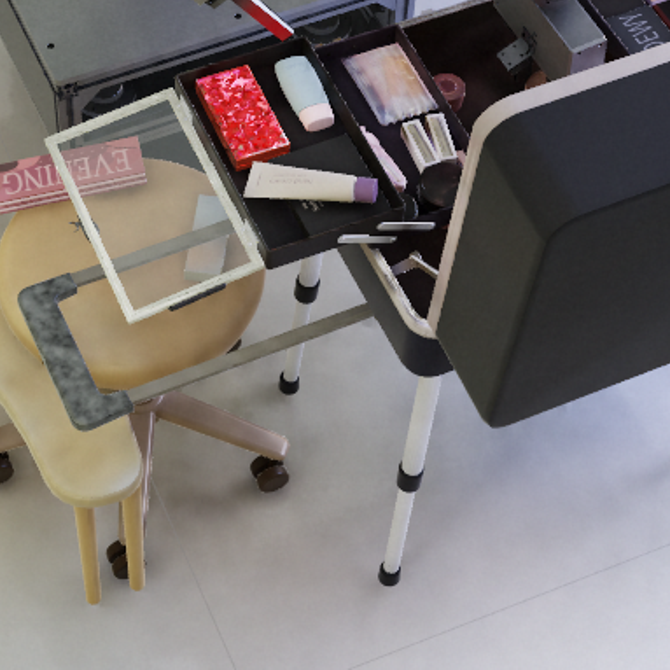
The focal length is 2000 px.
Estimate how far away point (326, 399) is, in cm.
273.5
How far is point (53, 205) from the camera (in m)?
2.42
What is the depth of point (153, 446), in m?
2.58
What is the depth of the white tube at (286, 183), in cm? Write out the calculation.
True size ≈ 11.4 cm
Opposite edges: (248, 179), (353, 192)
Apparent size = √((353 - 248)² + (192 - 179)²) = 106 px
Depth = focal length · true size / apparent size = 2000 · 11.4 / 106 = 215.1 cm
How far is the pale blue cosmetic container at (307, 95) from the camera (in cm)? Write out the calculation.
True size ≈ 4.1 cm
Opposite edges: (283, 92), (316, 75)
Apparent size = √((316 - 283)² + (92 - 75)²) = 37 px
Depth = focal length · true size / apparent size = 2000 · 4.1 / 37 = 221.6 cm
